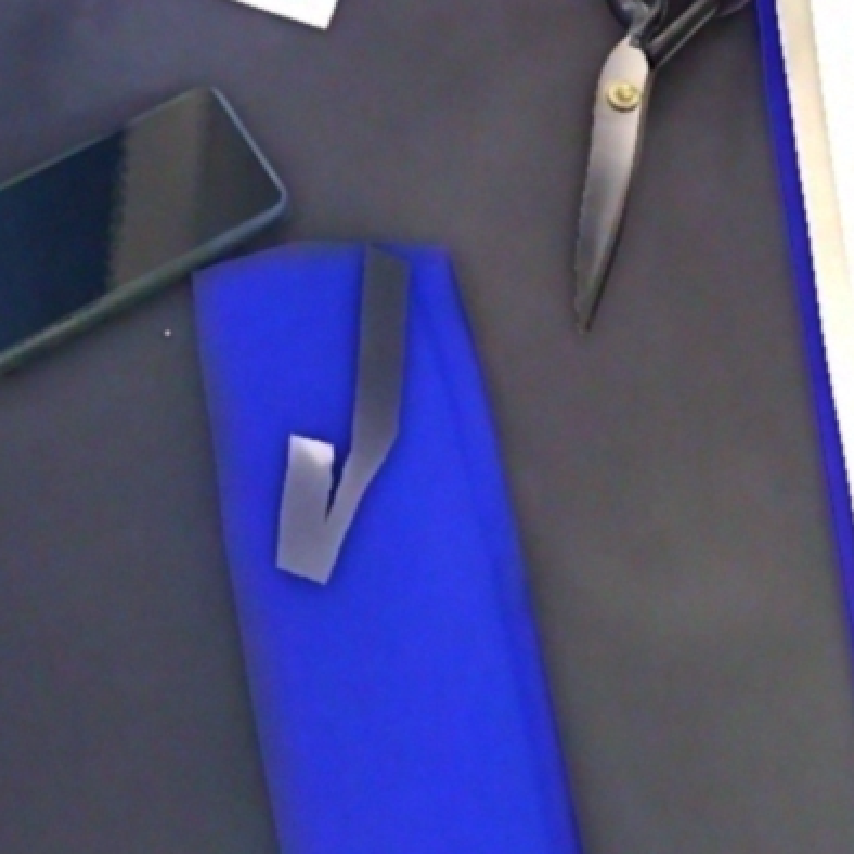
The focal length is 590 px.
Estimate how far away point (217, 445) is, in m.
0.251
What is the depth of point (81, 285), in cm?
25.9
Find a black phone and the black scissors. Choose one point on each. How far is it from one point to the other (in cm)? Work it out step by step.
Black phone: pixel (31, 263), depth ≈ 26.1 cm
Black scissors: pixel (616, 191), depth ≈ 28.3 cm
Gap across the image ≈ 27.2 cm
Depth gap = 28.3 - 26.1 = 2.2 cm
Straight-line distance = √(gap across the image² + depth gap²) = √(27.2² + 2.2²) = 27.3 cm
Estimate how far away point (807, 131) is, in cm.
30.0
